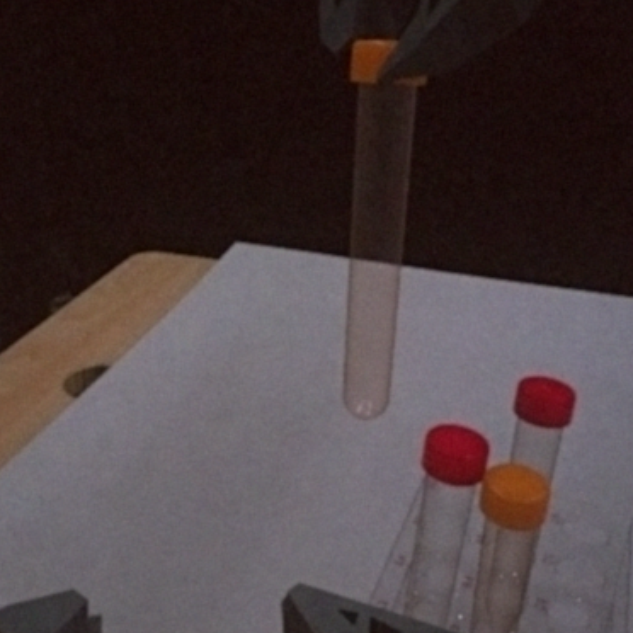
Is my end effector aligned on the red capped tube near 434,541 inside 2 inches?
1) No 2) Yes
1
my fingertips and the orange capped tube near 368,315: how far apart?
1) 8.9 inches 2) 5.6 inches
2
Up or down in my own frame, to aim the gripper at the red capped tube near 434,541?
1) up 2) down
2
